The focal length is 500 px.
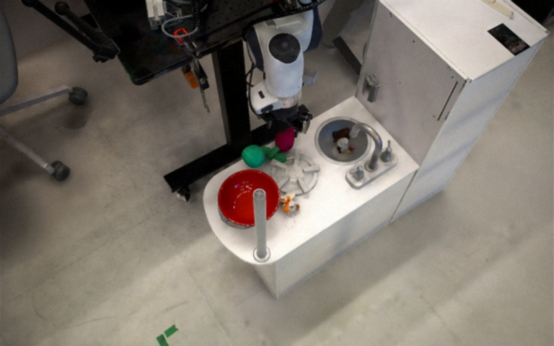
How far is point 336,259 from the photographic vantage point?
67.21 inches

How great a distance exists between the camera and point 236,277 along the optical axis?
1.684 meters

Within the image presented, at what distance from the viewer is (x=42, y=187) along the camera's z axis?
1850mm

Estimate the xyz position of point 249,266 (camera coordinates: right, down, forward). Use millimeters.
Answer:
(-93, 321, 1703)

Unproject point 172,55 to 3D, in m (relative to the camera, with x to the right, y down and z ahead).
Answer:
(-0.250, -0.279, 1.179)

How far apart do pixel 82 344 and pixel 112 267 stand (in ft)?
0.851

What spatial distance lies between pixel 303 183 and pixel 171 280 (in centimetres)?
64.5

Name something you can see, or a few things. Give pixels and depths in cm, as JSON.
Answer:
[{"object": "magenta plush toy", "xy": [287, 135], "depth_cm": 138.8}, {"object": "toy tap spout", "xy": [372, 132], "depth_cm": 125.2}]

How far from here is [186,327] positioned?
1608 mm

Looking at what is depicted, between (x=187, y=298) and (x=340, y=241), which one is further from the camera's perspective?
(x=187, y=298)

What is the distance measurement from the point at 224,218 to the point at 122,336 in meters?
0.626

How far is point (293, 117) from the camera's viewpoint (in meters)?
1.267

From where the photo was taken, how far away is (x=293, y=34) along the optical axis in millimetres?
1123

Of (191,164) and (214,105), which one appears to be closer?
(191,164)

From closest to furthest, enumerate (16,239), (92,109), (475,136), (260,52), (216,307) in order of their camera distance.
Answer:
(260,52)
(475,136)
(216,307)
(16,239)
(92,109)

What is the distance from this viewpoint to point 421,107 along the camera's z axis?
1243 millimetres

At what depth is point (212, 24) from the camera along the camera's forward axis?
121.6cm

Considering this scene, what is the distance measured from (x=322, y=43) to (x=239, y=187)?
108.9 cm
